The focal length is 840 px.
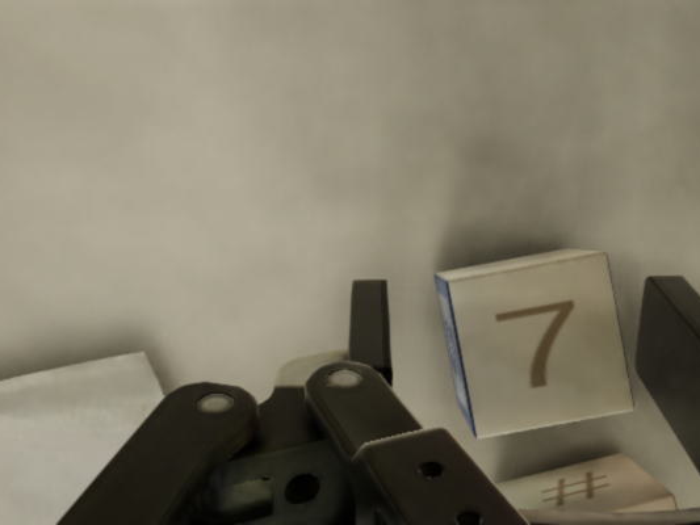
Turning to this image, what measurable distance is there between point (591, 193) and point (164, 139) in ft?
0.31

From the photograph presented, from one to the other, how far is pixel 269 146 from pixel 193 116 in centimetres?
1.8

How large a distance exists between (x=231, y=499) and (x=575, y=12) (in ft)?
0.42

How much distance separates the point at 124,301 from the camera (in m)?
0.19

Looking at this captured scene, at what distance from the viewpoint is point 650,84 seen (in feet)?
0.60

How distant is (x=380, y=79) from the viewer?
0.18 meters

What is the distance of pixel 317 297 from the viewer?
18.6cm

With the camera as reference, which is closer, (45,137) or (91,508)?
(91,508)

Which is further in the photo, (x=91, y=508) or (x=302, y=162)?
(x=302, y=162)

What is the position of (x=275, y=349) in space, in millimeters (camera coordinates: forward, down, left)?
(186, 19, 17)

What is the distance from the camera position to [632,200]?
0.18m

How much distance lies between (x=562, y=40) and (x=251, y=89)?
0.226 feet

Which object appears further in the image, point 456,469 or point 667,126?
point 667,126

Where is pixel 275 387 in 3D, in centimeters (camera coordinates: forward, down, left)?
(13.2, 2.0, 1.2)

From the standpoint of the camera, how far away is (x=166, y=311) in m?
0.19

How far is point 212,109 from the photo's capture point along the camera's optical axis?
18.5cm

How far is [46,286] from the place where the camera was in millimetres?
187
